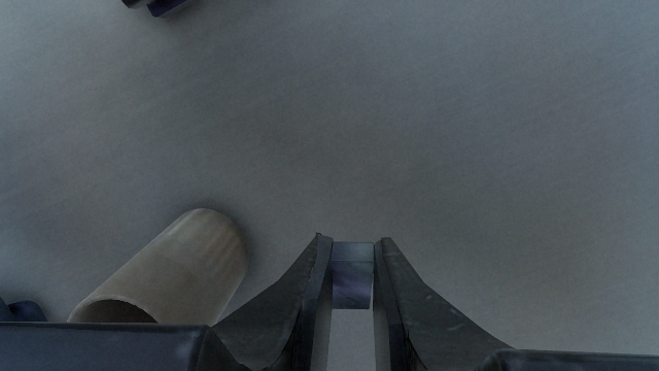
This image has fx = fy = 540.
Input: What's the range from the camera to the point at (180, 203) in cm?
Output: 30.2 cm
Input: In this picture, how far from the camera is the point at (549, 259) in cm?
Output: 28.9 cm
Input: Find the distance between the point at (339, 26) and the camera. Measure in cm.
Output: 26.8 cm
